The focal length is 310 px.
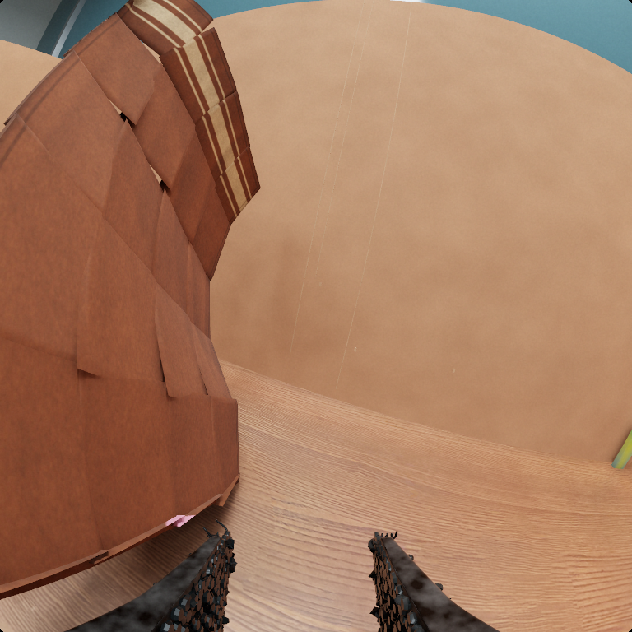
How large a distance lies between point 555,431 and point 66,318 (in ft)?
2.130

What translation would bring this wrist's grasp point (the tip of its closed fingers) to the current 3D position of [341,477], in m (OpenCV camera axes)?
(0.035, 0.128, 0.252)

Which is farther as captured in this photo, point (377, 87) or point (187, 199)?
point (377, 87)

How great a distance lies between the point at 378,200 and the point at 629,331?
1.667 ft

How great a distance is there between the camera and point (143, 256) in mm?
185

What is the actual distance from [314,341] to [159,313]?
1.127 feet

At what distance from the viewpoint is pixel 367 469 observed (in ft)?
1.149

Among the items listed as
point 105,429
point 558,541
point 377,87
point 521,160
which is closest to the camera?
point 105,429

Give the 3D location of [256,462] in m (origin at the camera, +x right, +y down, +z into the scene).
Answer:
(-0.070, 0.172, 0.328)

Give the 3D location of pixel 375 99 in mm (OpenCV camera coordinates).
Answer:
(98, -356, 411)

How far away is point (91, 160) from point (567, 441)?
2.373 feet

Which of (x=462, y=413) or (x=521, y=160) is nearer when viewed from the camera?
(x=521, y=160)

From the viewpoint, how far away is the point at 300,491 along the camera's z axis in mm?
295

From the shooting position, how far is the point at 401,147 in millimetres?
416

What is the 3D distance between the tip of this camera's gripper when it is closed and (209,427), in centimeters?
17.0

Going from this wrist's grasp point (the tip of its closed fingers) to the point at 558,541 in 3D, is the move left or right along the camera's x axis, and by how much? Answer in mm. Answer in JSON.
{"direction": "right", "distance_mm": 298}

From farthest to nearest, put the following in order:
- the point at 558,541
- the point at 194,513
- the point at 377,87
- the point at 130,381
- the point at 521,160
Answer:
1. the point at 377,87
2. the point at 521,160
3. the point at 558,541
4. the point at 194,513
5. the point at 130,381

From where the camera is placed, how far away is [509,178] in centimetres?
37.3

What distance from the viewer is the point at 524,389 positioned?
0.417m

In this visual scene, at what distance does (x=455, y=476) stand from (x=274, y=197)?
0.517 m

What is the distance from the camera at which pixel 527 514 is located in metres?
0.269

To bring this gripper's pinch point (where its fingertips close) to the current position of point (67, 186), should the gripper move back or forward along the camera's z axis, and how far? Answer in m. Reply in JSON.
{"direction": "forward", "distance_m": 0.026}

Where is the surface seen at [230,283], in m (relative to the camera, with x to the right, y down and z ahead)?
(-0.156, -0.060, 0.546)

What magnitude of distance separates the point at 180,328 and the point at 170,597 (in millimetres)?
215

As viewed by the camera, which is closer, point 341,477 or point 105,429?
point 105,429

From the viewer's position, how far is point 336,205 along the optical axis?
464 millimetres

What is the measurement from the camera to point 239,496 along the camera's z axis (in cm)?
26.9
